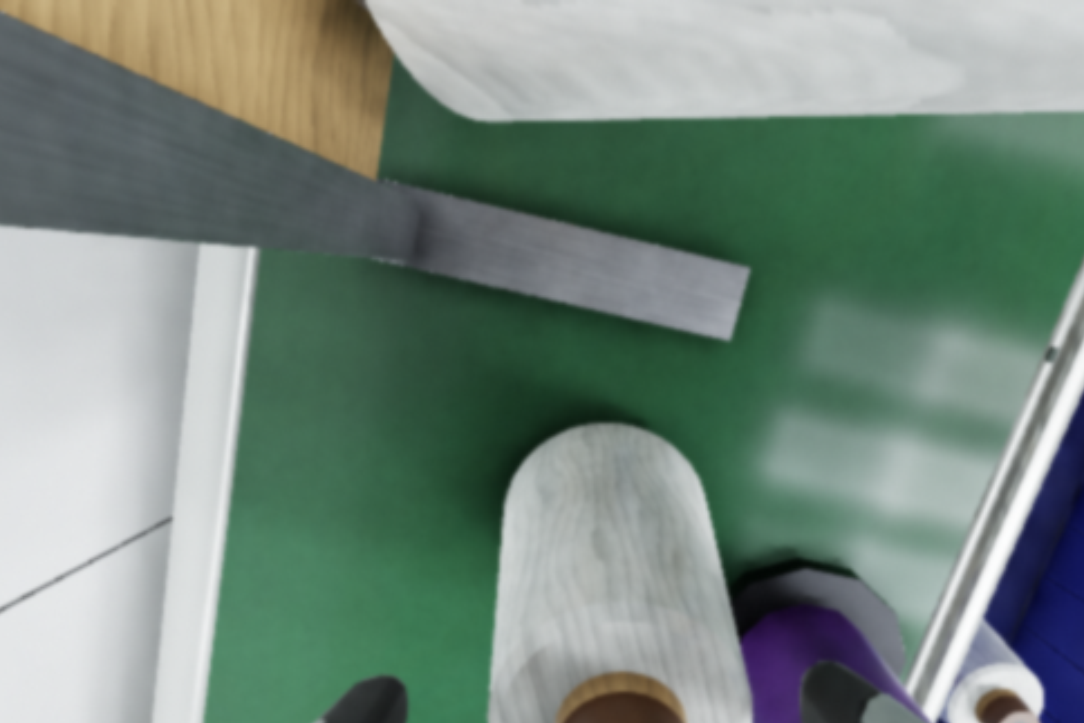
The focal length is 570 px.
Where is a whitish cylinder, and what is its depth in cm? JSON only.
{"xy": [617, 509], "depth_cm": 14.9}
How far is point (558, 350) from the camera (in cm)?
21.5
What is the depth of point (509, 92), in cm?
9.4
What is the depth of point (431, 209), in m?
0.190
